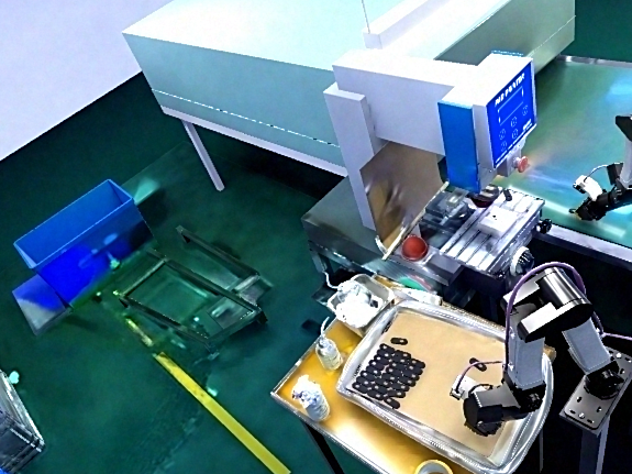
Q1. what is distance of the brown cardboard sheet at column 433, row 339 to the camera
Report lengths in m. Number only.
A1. 1.54

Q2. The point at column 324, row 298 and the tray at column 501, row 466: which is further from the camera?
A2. point at column 324, row 298

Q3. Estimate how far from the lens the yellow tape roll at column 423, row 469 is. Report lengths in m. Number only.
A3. 1.32

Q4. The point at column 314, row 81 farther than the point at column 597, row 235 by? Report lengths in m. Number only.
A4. 0.39

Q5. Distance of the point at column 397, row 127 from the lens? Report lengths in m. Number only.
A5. 1.48

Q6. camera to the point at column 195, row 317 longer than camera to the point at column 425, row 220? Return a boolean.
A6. True

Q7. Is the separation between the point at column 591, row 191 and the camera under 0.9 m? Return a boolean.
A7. False

